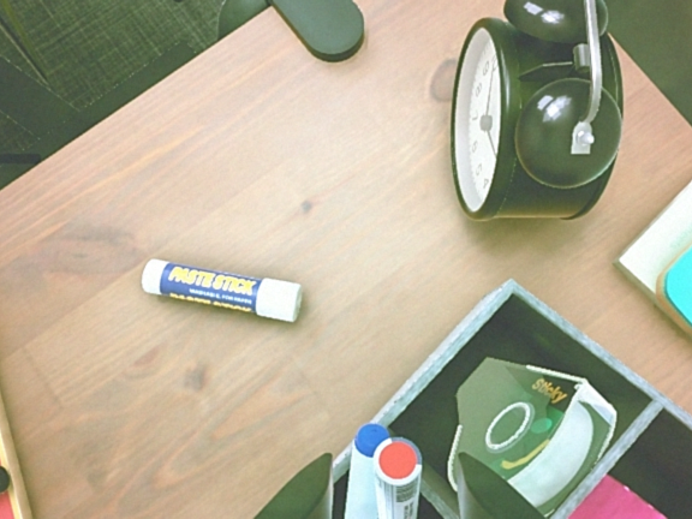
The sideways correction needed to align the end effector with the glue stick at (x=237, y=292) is 7.9 cm left.
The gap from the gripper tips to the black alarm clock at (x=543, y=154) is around 13.4 cm.
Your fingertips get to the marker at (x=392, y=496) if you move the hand 0.0 cm right, 1.3 cm down and 1.1 cm forward.
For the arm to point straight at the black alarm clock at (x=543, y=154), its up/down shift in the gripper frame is 10.8 cm up.
